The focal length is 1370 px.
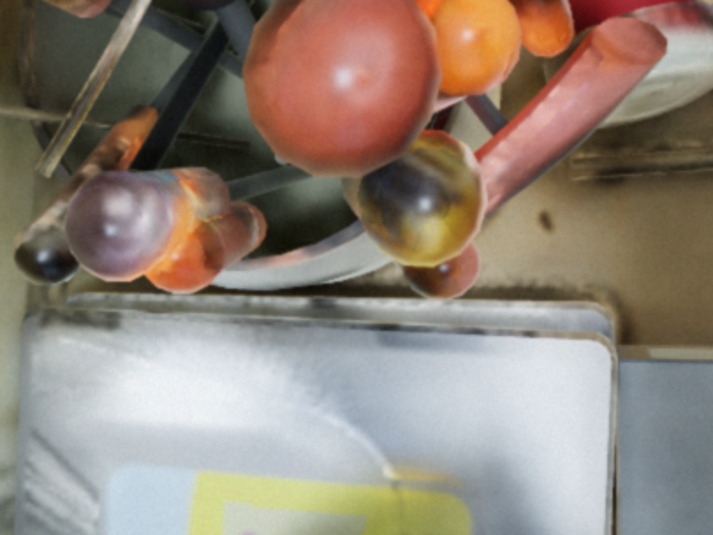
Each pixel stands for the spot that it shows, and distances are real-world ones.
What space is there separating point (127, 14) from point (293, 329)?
0.150 meters

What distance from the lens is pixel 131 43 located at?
1.536 feet

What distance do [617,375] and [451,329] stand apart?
5.0 cm

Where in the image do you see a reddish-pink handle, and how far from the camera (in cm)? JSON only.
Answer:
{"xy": [592, 92], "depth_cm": 29.1}

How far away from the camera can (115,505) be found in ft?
1.396

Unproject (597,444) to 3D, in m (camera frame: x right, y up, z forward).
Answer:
(0.071, -0.052, 0.403)

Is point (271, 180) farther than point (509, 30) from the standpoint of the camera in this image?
Yes

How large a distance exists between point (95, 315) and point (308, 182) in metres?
0.096

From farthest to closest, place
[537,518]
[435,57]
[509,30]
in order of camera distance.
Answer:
[537,518], [509,30], [435,57]

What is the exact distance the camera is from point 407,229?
27.7 cm

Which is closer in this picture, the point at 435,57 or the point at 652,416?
the point at 435,57

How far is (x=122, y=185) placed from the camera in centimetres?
29.8

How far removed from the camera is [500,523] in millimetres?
408

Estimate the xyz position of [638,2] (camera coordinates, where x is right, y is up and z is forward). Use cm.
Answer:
(8.5, 8.0, 41.7)

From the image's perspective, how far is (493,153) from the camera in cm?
32.2

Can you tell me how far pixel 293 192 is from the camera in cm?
48.1

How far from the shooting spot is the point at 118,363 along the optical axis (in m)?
0.425

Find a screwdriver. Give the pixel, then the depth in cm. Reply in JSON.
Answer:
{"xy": [323, 48], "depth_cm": 23.9}

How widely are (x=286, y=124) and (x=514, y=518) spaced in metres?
0.199
